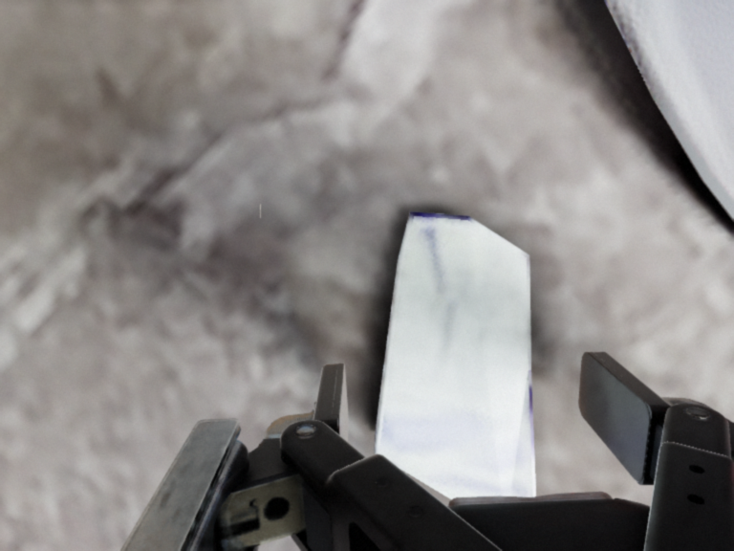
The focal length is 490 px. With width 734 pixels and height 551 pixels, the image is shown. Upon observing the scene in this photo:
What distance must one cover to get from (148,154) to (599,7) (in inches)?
6.40

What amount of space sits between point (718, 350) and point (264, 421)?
0.527 feet

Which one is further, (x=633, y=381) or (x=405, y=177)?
(x=405, y=177)

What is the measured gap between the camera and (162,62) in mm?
172

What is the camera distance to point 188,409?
18.0 cm

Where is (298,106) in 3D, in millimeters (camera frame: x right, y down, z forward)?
(-24, -59, 172)

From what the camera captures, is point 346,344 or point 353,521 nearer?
point 353,521

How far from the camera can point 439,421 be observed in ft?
0.521

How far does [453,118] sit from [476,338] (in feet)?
0.247

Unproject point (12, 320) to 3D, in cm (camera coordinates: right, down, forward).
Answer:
(-12.9, 1.7, 18.0)

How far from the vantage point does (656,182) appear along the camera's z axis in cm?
16.8

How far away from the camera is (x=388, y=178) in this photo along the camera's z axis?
17.2 cm

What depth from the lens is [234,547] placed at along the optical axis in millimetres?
105

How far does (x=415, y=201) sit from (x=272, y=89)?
0.063 meters

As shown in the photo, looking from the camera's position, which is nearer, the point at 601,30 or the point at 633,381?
the point at 633,381

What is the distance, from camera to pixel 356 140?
6.76 inches

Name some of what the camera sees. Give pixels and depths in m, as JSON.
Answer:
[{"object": "white paper scrap", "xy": [431, 425], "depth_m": 0.159}]

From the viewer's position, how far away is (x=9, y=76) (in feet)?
0.569
